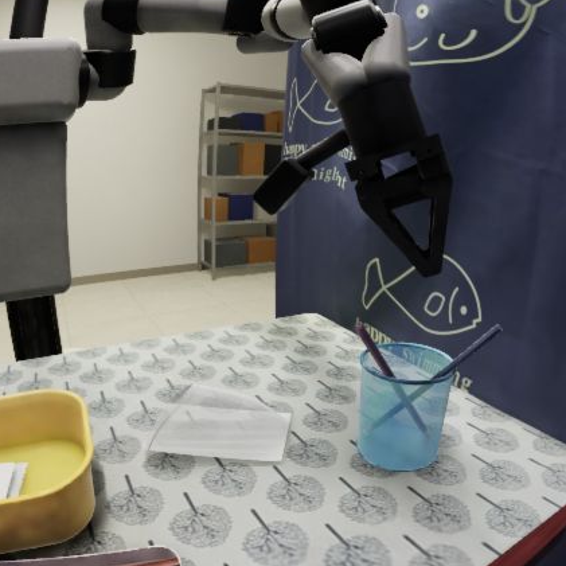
How far is the blue pen cup at (390, 416) from where the picture was taken, in mm? Tell me briefly.
It's roughly 366 mm from the lens.
I need to know: is the spot at pixel (511, 420) over 290 mm from the camera?
Yes
What's the range from the camera to the white translucent bag at (174, 430), in mm? Tell me briefly.
376 mm.
What is the direct line distance between the white translucent bag at (174, 430) and the spot at pixel (175, 348), in mm? Tell me briefly.
Around 294 mm.
How much distance separates the camera from the spot at pixel (377, 92), in mm? Tell me briefly.
280 mm, roughly.
Depth to the spot at pixel (114, 45), please. [mm] Tell me briefly.
It's roughly 623 mm from the lens.
How far is the spot at pixel (18, 215) from me, looking through this camera, in mm? Tell me briefly.
619 mm.
Are the camera and the spot at pixel (253, 362) separated by more than 930 mm?
No
